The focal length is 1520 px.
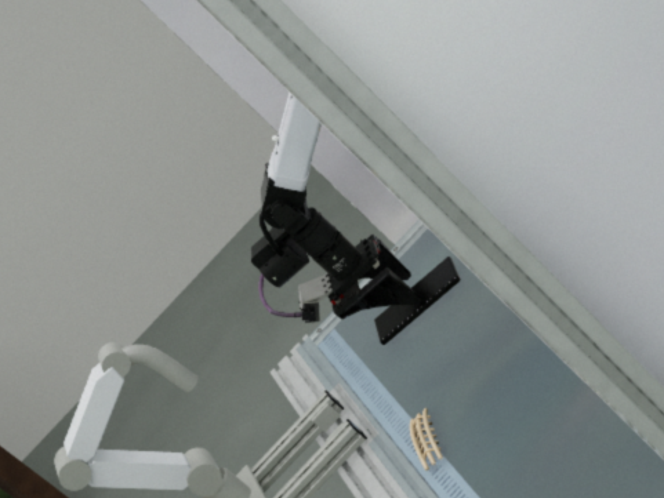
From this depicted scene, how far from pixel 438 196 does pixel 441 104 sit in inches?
2.81

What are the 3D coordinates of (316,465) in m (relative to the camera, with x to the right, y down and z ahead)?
(-0.022, 0.309, 2.159)

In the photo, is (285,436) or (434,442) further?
(285,436)

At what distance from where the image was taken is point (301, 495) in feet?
7.130

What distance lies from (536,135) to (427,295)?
1131 millimetres

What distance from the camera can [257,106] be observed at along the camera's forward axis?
240.8 cm

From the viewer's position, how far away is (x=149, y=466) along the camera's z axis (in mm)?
2156

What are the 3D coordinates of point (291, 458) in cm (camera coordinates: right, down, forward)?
(-6.0, 31.5, 227.4)

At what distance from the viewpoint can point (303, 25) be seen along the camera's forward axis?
1057 millimetres

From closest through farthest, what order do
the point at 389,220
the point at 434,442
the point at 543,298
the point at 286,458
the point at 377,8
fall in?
the point at 377,8 → the point at 543,298 → the point at 434,442 → the point at 286,458 → the point at 389,220

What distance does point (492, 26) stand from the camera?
1.141 m

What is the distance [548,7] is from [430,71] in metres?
0.104

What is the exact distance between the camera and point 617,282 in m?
1.233

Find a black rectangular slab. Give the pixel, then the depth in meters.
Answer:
(438, 284), 2.295 meters

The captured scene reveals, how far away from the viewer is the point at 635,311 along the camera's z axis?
1.246m

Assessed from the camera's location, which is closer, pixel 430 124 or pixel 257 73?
pixel 430 124

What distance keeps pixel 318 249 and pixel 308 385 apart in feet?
0.917

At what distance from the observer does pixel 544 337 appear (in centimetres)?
118.1
